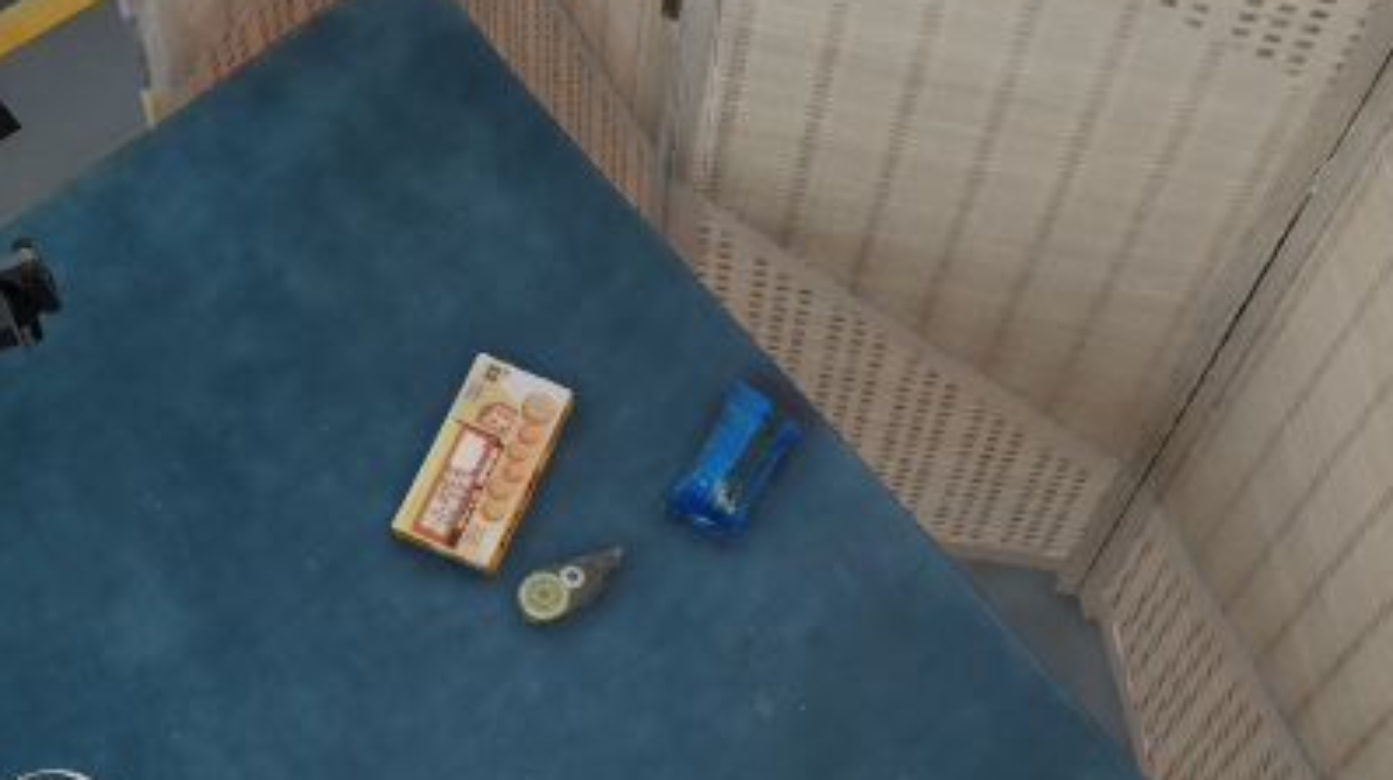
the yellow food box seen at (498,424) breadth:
0.08 m
